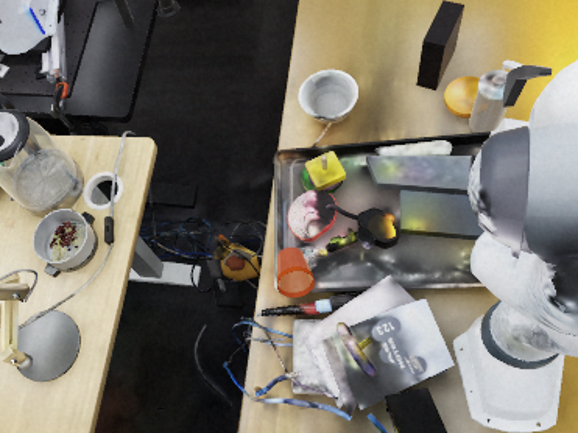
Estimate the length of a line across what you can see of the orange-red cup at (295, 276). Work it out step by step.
Physical span ~ 10.0 cm
Endpoints: (295, 248), (295, 297)
Span in pixels = 297 - 248 = 49 px
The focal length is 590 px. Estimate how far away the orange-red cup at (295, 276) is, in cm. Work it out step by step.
Depth = focal length * physical span / span in pixels = 590 * 10.0 / 49 = 120.4 cm
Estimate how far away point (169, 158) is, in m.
2.265
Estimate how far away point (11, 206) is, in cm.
137.1
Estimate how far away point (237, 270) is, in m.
1.968
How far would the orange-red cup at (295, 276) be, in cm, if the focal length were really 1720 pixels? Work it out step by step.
Depth = focal length * physical span / span in pixels = 1720 * 10.0 / 49 = 351.0 cm
